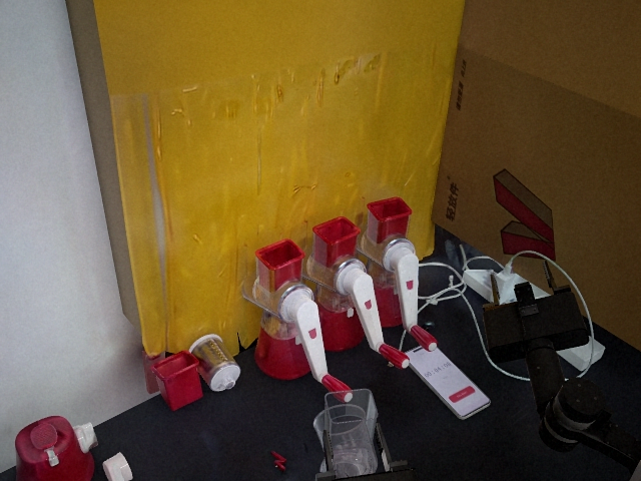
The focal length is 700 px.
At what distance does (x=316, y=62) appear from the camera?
42.12 inches

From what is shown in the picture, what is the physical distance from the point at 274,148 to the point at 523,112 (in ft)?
1.412

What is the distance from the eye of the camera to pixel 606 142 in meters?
1.089

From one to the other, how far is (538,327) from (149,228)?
0.601 metres

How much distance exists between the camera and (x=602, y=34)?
1029 millimetres

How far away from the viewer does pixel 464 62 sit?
1256 millimetres

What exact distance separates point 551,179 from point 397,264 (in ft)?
0.980

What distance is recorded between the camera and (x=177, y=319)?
46.33 inches

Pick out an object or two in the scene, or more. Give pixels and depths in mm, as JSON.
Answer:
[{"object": "smartphone", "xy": [439, 373], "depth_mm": 1252}, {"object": "assembled red grater", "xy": [343, 317], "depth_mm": 1259}]

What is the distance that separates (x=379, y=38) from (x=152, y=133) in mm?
401

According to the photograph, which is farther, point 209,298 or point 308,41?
point 209,298

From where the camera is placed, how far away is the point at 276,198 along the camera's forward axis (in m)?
1.170

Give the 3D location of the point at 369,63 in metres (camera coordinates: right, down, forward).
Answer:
(0.078, -0.285, 1.136)

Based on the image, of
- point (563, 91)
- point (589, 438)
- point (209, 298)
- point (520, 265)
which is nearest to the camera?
point (589, 438)

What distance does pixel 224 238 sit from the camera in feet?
3.759

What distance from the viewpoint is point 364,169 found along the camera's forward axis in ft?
4.152

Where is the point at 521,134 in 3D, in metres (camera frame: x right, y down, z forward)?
(0.346, -0.182, 1.214)
